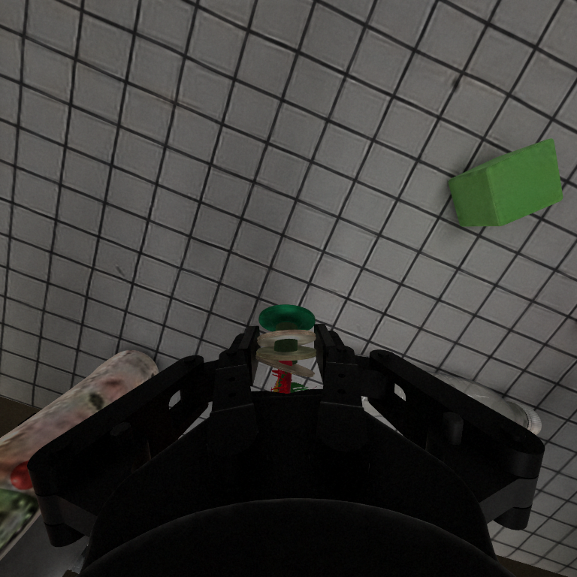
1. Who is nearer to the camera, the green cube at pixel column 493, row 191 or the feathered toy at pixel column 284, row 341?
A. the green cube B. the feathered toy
B
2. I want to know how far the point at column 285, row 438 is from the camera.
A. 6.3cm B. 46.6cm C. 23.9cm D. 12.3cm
A
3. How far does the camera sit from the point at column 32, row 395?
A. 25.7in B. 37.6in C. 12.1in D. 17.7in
C
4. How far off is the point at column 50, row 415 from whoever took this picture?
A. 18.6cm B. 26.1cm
A
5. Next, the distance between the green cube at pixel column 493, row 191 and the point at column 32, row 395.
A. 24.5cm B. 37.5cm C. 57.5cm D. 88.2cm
C
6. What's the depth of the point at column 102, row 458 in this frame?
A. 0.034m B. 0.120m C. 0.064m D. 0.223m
C
